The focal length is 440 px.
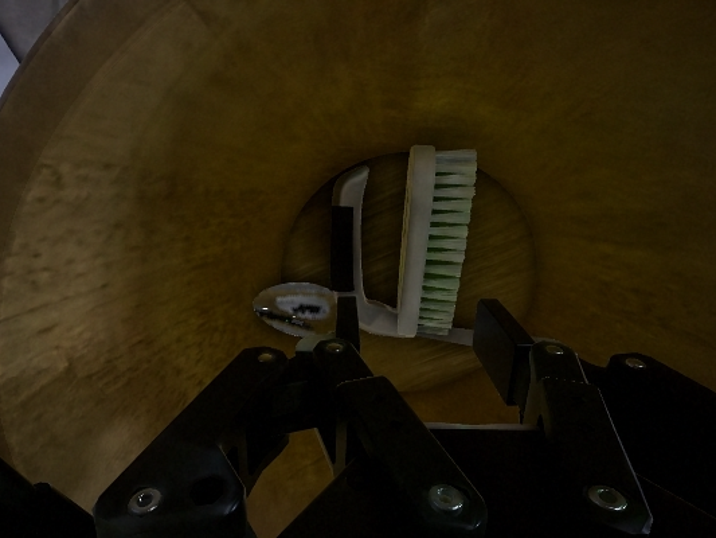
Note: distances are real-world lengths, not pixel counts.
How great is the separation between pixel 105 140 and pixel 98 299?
6.3 cm

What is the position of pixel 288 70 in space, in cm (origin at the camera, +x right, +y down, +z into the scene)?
(-2.4, -6.8, 15.0)

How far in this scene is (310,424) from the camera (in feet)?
0.390

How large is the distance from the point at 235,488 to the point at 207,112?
11.7 cm

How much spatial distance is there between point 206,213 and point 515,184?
163 millimetres

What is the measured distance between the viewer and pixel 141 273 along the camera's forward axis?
169mm

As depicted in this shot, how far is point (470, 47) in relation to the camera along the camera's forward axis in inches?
6.40

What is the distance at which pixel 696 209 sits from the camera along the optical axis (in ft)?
0.614

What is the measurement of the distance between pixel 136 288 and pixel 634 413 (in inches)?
6.70

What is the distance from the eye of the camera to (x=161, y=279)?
0.181 m

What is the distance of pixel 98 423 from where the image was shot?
0.530ft

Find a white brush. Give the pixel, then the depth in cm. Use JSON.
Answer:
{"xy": [439, 257], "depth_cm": 22.2}

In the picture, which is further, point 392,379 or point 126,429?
point 392,379

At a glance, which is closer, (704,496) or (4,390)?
(704,496)

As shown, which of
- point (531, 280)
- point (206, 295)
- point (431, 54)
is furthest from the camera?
point (531, 280)

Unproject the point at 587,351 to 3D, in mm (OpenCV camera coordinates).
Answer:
(126, 46, 250)

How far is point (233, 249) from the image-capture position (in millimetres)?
216

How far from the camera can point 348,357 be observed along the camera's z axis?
0.116 m
